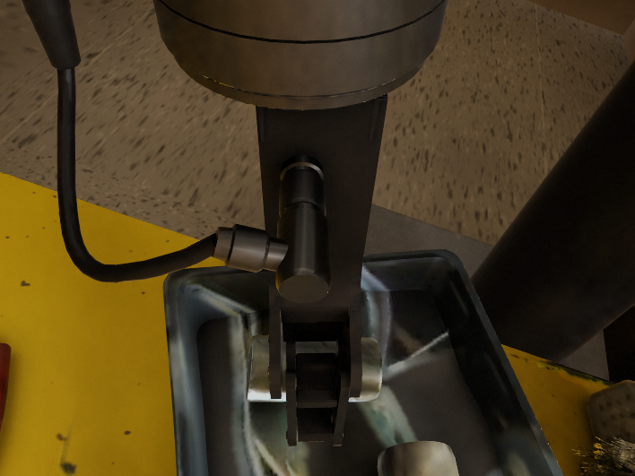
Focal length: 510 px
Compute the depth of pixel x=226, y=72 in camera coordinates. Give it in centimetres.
~8.6 centimeters.

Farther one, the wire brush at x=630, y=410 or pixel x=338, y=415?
The wire brush at x=630, y=410.

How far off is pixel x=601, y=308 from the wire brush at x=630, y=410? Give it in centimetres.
~13.8 centimeters.

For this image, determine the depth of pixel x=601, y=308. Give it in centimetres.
~44.4 centimeters.

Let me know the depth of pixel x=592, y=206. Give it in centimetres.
~39.3 centimeters.

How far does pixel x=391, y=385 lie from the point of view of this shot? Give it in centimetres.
~25.7 centimeters.

